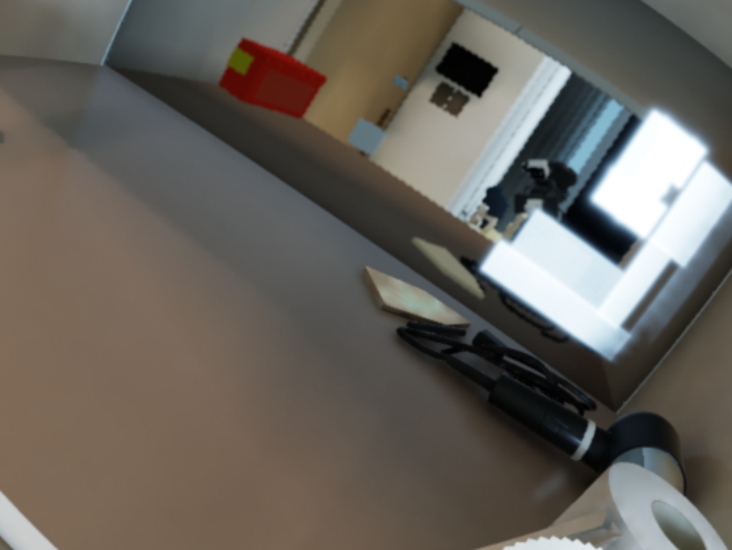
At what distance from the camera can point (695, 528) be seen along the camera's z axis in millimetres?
194

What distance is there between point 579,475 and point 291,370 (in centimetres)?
26.3

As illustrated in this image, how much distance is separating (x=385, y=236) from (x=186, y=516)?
1.586ft

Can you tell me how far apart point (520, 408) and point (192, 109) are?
0.576 meters

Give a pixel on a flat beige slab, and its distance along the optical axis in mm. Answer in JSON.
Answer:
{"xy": [392, 293], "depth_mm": 520}

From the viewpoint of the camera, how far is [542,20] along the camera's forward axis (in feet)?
1.777

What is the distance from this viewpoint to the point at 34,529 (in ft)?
0.510

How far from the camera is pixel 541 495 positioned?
352 millimetres

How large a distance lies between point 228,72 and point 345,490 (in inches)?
23.06

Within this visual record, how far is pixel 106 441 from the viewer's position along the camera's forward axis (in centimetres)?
21.0

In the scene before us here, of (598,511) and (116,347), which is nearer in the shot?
(598,511)

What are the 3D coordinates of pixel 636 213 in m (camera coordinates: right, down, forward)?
(0.304, -0.075, 0.551)

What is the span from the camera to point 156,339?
0.289 metres

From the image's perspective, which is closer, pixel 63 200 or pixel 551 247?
pixel 63 200

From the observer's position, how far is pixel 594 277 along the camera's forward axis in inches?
22.83

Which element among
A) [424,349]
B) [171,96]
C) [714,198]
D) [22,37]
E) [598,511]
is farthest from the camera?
[171,96]

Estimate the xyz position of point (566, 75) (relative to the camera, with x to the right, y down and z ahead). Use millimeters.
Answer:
(219, -228, 547)

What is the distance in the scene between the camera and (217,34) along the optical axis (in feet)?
2.188
